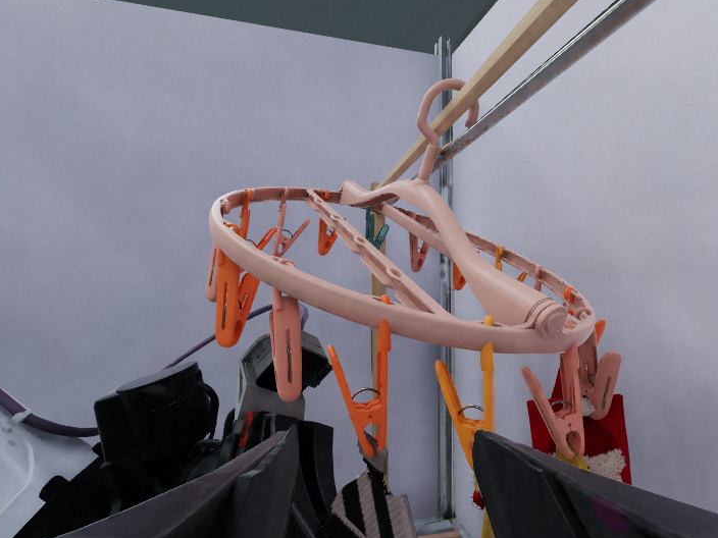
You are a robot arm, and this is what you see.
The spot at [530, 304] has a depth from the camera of 0.20 m.
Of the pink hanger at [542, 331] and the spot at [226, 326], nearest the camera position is the pink hanger at [542, 331].
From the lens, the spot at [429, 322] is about 0.18 m away.
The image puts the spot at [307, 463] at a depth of 0.23 m.
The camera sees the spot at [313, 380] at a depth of 0.27 m.
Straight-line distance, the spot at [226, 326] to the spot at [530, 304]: 0.19 m.
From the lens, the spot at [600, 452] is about 0.25 m away.
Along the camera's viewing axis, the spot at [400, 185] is 0.33 m out.
